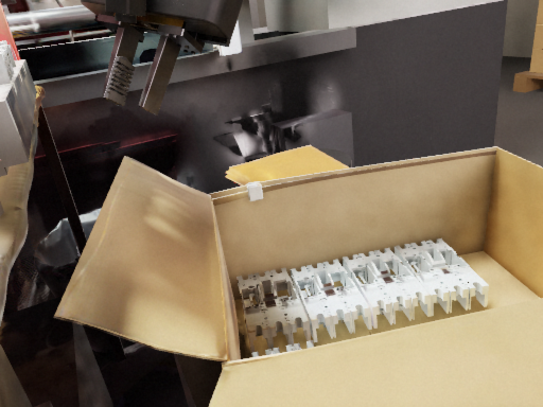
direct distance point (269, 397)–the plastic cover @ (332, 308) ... 275 mm.
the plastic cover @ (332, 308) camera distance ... 536 mm.
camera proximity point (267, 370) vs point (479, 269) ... Point (267, 370).
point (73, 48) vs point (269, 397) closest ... Point (269, 397).
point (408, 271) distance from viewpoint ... 586 mm.
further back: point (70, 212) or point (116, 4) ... Point (70, 212).
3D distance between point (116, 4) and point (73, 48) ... 760 mm.
